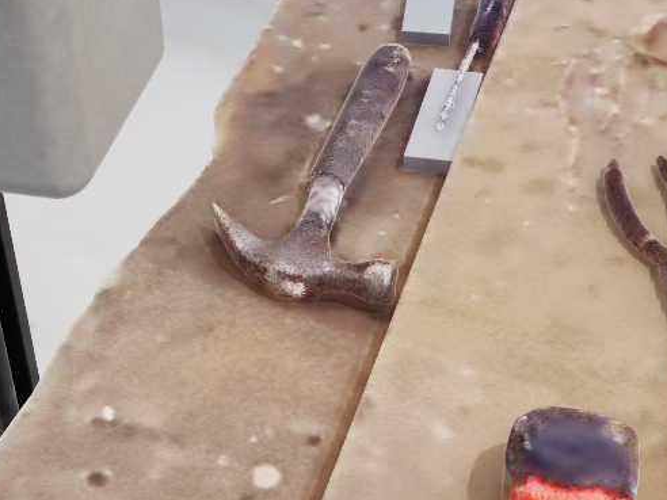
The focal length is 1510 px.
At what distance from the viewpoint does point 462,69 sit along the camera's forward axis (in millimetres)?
1045

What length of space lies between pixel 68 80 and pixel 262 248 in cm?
16.0

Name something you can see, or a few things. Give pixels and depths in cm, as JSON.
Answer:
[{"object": "dark purple screwdriver", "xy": [484, 38], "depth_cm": 107.4}, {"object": "grey rectangular block", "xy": [422, 4], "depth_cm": 112.8}]

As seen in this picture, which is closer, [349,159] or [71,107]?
[71,107]

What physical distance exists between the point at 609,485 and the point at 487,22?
1.557ft

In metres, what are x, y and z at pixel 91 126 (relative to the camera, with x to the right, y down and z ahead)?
(-0.132, -0.067, 0.825)

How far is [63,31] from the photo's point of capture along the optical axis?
0.774m

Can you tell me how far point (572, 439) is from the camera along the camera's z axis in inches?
28.07

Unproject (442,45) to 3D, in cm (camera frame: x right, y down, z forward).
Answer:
(8.0, -15.0, 110.2)

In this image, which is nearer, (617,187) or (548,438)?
(548,438)

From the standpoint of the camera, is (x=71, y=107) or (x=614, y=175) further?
(x=614, y=175)

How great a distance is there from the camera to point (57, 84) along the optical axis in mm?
788

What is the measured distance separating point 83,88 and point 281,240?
0.507ft

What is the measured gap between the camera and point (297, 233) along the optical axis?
0.893 meters

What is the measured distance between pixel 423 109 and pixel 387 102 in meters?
0.029

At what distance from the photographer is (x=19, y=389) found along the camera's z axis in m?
1.105

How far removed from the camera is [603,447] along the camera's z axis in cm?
70.9

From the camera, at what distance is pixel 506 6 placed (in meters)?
1.109
